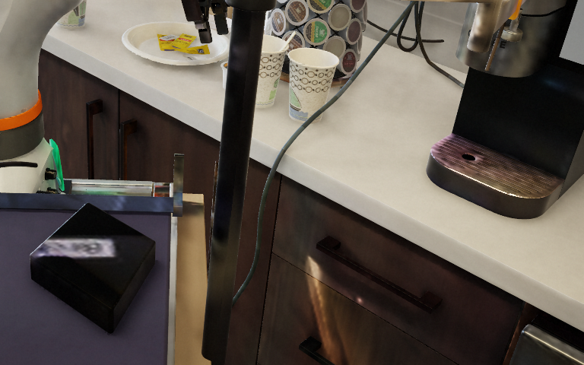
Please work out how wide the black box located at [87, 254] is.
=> 10.0 cm
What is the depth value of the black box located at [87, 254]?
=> 64.8 cm
